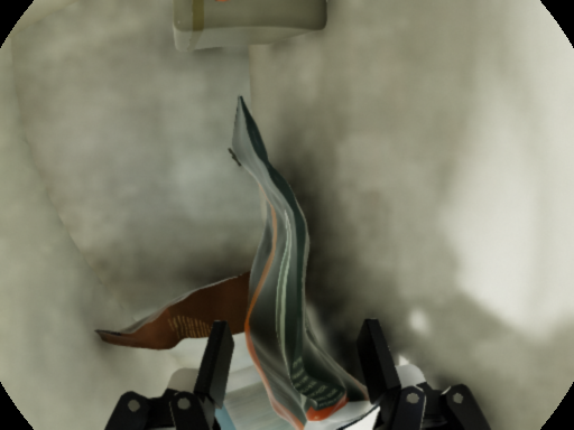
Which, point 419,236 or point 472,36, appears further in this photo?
point 419,236

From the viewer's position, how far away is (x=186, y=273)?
0.258 m

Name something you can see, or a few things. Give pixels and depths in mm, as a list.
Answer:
- green coffee packet (299,382): 69 mm

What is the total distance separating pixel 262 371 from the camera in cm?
11.6

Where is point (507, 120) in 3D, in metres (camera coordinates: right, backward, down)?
(0.050, -0.031, -0.021)

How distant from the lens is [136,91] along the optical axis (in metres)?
0.137

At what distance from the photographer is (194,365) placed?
1.300ft

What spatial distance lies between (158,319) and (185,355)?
27.6 cm

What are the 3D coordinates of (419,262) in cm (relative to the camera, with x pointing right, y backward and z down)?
(4.6, -6.9, 1.7)

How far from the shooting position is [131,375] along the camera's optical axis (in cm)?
17.8

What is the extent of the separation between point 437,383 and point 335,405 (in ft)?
0.149

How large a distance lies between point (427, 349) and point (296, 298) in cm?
6.1

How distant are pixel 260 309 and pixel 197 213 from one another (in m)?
0.139

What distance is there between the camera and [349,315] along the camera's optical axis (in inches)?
4.99

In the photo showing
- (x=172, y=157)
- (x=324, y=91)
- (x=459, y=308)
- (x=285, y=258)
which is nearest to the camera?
(x=459, y=308)

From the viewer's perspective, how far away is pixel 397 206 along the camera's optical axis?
0.243 ft

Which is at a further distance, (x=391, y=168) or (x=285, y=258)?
(x=285, y=258)

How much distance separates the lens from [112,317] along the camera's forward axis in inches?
7.89
